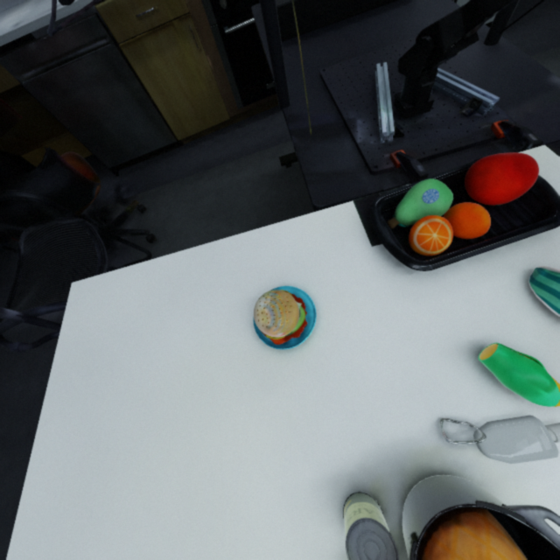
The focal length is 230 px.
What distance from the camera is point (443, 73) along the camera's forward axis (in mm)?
540

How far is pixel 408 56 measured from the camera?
0.443 m

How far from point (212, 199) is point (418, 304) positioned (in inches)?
61.98

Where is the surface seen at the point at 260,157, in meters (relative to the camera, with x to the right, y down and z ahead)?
(-0.146, -0.913, 1.706)

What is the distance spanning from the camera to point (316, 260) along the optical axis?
0.399m

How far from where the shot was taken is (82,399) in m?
0.380

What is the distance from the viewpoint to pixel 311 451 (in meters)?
0.290

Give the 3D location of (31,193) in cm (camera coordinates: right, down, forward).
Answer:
(-100.6, -34.8, 92.9)

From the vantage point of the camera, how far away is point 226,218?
152.3 centimetres

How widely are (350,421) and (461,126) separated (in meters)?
0.631

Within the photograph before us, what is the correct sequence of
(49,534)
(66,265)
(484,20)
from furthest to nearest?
(66,265) > (484,20) > (49,534)

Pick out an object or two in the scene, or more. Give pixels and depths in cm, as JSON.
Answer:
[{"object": "large red plush", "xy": [517, 171], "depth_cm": 30.7}, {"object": "toy hamburger", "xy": [281, 311], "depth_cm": 30.2}, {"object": "black office chair", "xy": [56, 246], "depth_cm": 101.3}, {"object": "tin can", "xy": [369, 545], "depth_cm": 20.3}, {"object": "orange plush", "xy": [463, 219], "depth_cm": 33.2}]

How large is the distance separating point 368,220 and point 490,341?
0.805 ft

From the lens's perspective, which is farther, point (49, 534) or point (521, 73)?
point (521, 73)

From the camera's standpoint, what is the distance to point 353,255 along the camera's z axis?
38.9 centimetres

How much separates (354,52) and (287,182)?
85.2cm

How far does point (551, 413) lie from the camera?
26.0 cm

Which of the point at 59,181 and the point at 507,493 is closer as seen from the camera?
the point at 507,493
